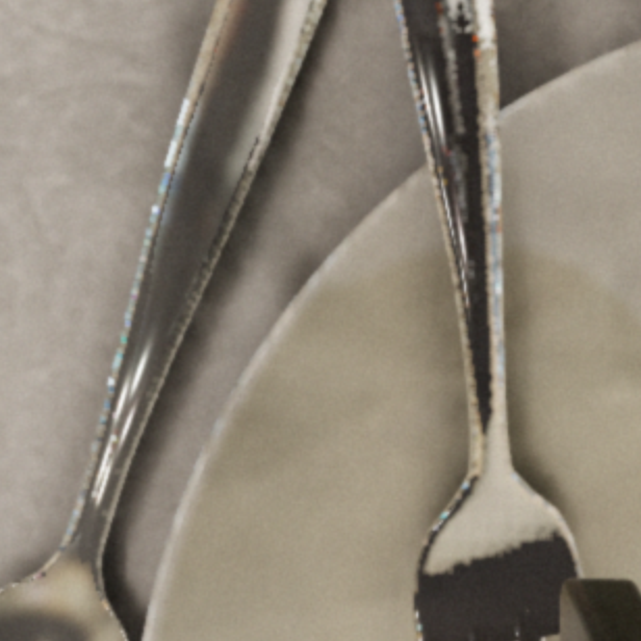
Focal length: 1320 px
Estimate the distance from the camera to the fork @ (513, 577). I need it in inches. Tell me briefly.
Answer: 7.9 inches from the camera.
Work out how far the surface at (42, 98) is from the fork @ (513, 577). I need it in inches. Tell me briefly.
Answer: Around 4.2 inches, point to point.
Quick one: depth of the surface at (42, 98) (inches)? Tell me briefly.
Answer: That's 8.4 inches.
Compute the depth of the surface at (425, 383) in camera coordinates. I need it in inches. Tell me briefly.
Answer: It's 7.7 inches away.
How far does the surface at (633, 300) lie from the point of view of this shot (inches)? Tell me briefly.
Answer: That's 7.9 inches.
How much distance separates the camera from the surface at (21, 213) (inches)? Tell me briefly.
Answer: Estimated at 8.4 inches.
I need the actual distance from the surface at (627, 26) to the surface at (425, 383), not the on-screen one. I need it in inches. Tell me briefly.
Answer: About 2.7 inches apart.
